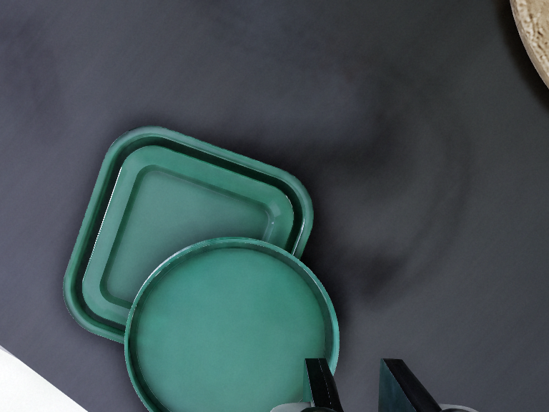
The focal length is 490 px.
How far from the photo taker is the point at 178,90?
20.0 cm

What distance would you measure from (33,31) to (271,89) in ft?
0.332

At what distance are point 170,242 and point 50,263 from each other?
0.054 metres

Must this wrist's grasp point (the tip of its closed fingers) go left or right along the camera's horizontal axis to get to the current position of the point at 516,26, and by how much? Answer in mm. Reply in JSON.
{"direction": "right", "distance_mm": 71}

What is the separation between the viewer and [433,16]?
0.658 ft

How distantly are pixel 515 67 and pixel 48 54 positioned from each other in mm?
191

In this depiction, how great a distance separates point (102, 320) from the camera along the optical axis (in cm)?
20.5

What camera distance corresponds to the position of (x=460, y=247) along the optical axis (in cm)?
20.9

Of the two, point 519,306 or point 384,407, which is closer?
point 384,407

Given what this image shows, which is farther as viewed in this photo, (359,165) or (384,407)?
(359,165)

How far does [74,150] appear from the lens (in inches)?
7.89

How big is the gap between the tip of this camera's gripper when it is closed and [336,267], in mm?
57

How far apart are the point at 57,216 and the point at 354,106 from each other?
0.435 ft

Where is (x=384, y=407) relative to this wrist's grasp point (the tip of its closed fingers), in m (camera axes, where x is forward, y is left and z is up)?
(-0.007, -0.009, -0.003)

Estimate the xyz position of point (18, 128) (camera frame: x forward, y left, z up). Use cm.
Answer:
(19.9, 10.7, 3.2)

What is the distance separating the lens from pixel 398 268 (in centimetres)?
20.9

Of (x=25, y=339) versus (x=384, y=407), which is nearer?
(x=384, y=407)

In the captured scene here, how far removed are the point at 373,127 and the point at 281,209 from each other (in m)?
0.051

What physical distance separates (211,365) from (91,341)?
0.054 meters

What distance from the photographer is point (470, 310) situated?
21.1cm

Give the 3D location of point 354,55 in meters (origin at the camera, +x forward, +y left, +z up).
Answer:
(0.201, -0.032, 0.061)

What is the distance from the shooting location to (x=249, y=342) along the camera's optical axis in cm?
20.0

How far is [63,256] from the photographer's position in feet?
0.669

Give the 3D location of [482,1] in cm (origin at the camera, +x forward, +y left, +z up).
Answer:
(20.1, -8.4, 8.2)
